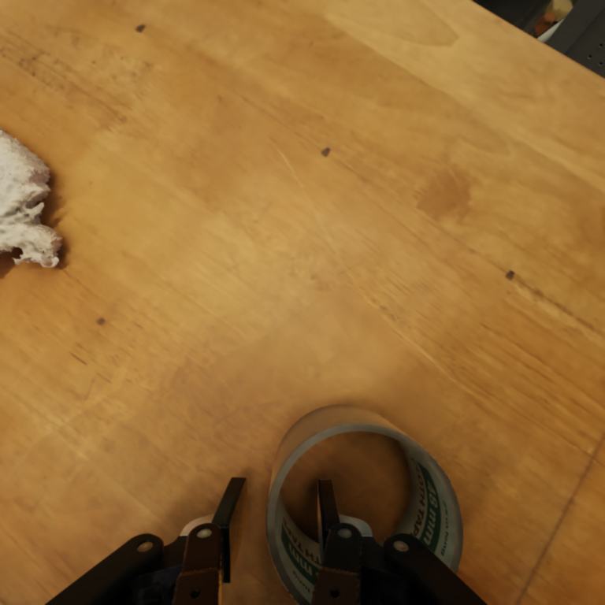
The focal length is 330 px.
Kindly provide the distance between the tape roll at <291, 555> and the point at <129, 365>. Tell me briefly.
Answer:
Straight line: 128 mm.
How far is the tape roll at <291, 555> from where the picture was taken? Tell me briefly.
Answer:
143 mm, roughly.
What's the depth to the point at <220, 175>? Tell me briefly.
Answer:
Depth: 205 mm.
what is distance of the point at <129, 365> to the camera
Tell me briefly.
Answer:
188 mm.
Depth to the point at <235, 38>, please. Tell me briefly.
Answer:
Roughly 220 mm.
I need the actual distance from the point at <388, 509> to the point at <220, 175>, not the on-screen one. Answer in a sentence.
Answer:
The distance is about 216 mm.
Estimate how far from the lens the point at <476, 410> is. Tell me briefly.
Answer:
Around 183 mm.
How far does the point at <12, 326> sit from the point at <235, 38>? Tell me briefly.
Answer:
Best guess: 229 mm.
